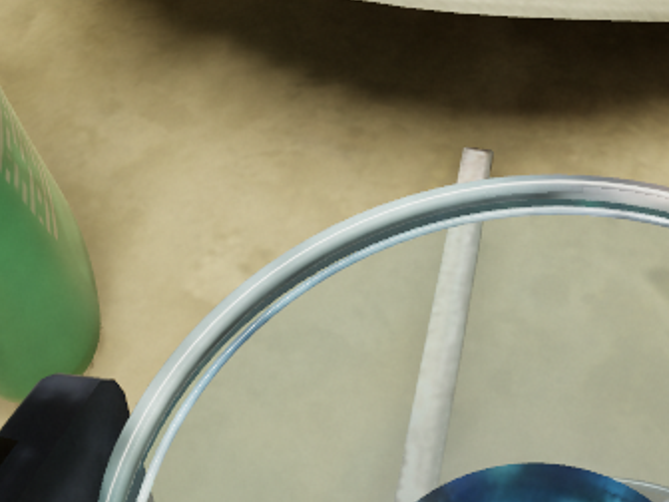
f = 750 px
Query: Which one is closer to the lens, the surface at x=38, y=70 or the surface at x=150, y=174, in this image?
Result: surface at x=150, y=174
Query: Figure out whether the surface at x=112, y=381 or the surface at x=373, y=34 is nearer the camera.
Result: surface at x=112, y=381
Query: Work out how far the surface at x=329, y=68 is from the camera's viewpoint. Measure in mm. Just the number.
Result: 247
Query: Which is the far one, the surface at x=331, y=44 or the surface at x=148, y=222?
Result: surface at x=331, y=44
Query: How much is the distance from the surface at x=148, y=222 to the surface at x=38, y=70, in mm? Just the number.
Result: 94
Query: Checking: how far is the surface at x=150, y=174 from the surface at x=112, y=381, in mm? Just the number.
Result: 171
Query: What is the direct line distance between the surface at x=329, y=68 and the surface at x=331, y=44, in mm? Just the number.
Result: 13
